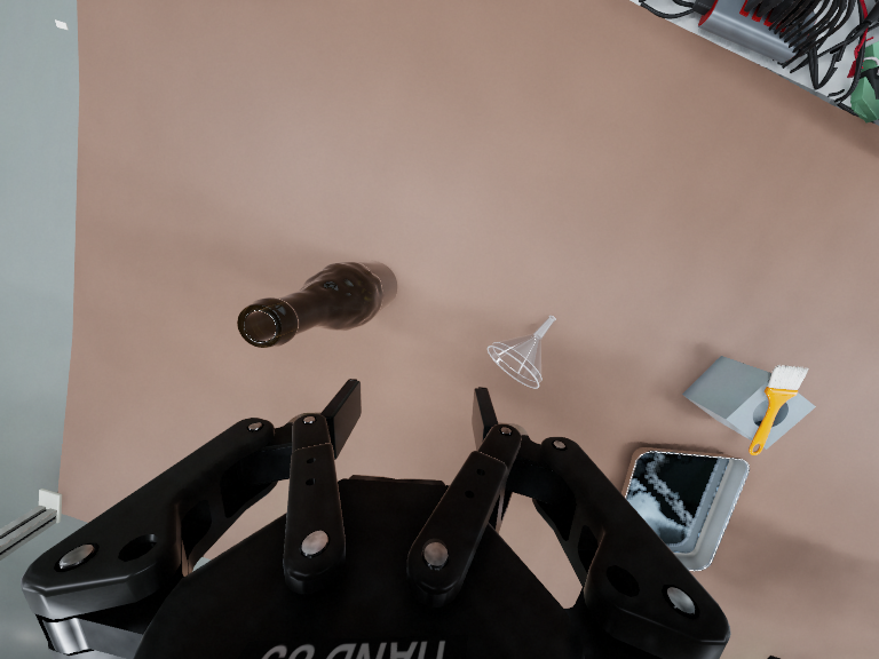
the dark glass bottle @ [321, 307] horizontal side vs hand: Left
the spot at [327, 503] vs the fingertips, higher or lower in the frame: Lower
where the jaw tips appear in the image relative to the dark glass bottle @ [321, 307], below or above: Below
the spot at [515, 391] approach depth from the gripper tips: 31.7 cm
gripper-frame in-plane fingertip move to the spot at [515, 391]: Right by 14.2 cm, down by 15.8 cm
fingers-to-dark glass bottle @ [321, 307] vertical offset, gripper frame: Up by 3.8 cm
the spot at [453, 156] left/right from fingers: Right by 2.5 cm
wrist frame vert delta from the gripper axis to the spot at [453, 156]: Up by 22.3 cm
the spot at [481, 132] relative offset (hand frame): Right by 6.5 cm, up by 25.4 cm, forward by 32.1 cm
